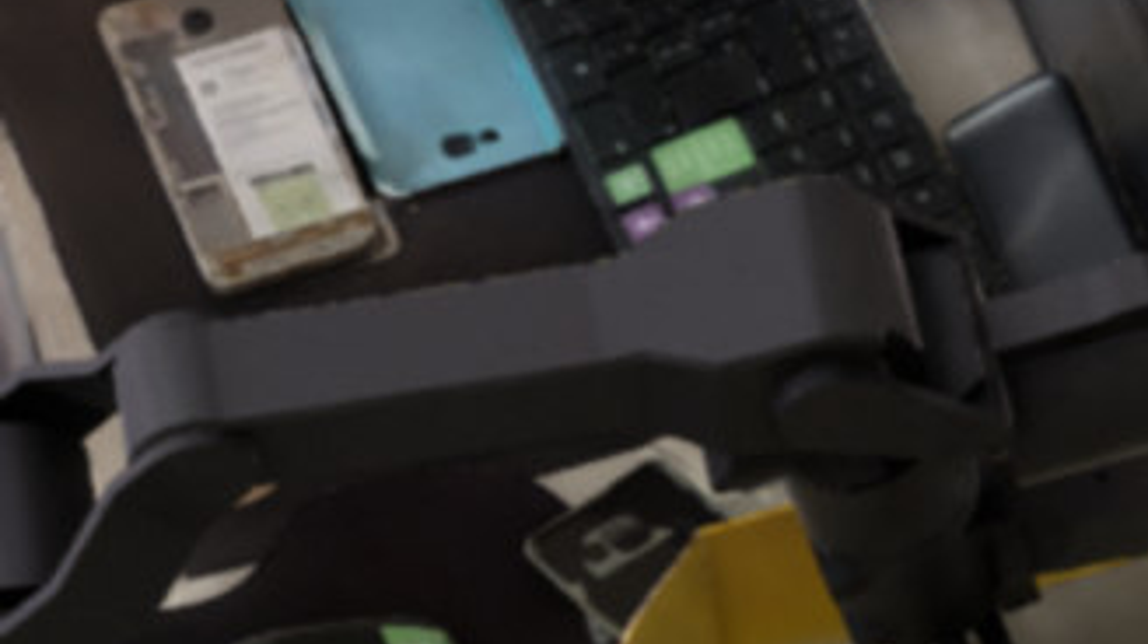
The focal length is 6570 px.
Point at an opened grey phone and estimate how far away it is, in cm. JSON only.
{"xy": [148, 47], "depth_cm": 252.0}
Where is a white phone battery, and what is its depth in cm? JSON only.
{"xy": [243, 134], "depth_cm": 249.6}
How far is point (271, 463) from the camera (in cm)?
190.6
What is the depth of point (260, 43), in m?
2.523
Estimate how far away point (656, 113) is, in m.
2.495
